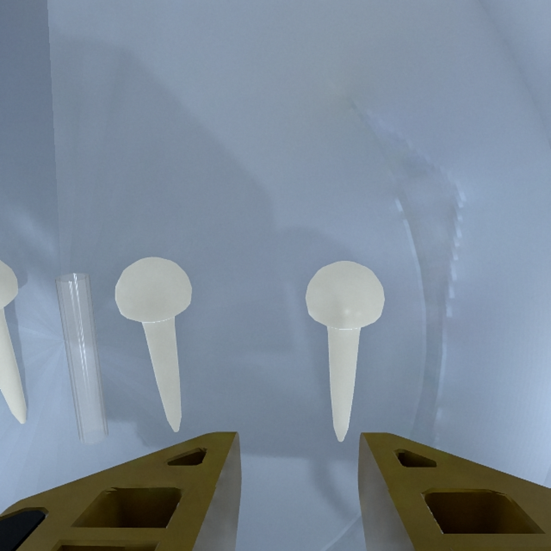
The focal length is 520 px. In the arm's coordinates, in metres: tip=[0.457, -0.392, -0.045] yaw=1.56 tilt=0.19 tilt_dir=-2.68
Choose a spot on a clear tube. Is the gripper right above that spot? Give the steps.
Clear tube: at (71, 290)
Spot straight below the gripper: (305, 376)
Gap right in the picture ≈ -0.050 m
Gap up in the picture ≈ 0.022 m
Picture right, in the arm's axes = (cos(yaw), sin(yaw)) = (cos(1.56), sin(1.56)) = (0.011, 1.000)
Picture up, in the arm's axes = (-sin(yaw), cos(yaw)) = (-1.000, 0.011)
Move = gap right × picture right + gap up × picture up = -0.050 × (0.011, 1.000) + 0.022 × (-1.000, 0.011) = (-0.023, -0.050) m
Goal = tip + move = (0.457, -0.392) + (-0.023, -0.050) = (0.434, -0.442) m
Distance to move = √((-0.023)² + (-0.050)²) = 0.055 m
Lined up (within 0.02 m)? 0.055 ≥ 0.02, so no
